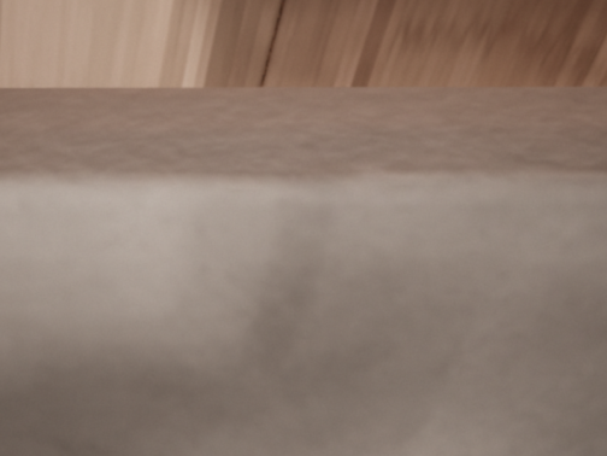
Depth estimate for the spot at pixel x=1, y=253, please. Answer: 69mm
Find the depth of the spot at pixel x=426, y=21. Answer: 185mm
Estimate how far from the lens the spot at pixel x=166, y=36 is. Answer: 187mm
How far from the camera would you say the spot at pixel x=60, y=101 is? Answer: 76mm
From the camera's point of view, is the spot at pixel x=111, y=238 or the spot at pixel x=34, y=17 farther away? Answer: The spot at pixel x=34, y=17
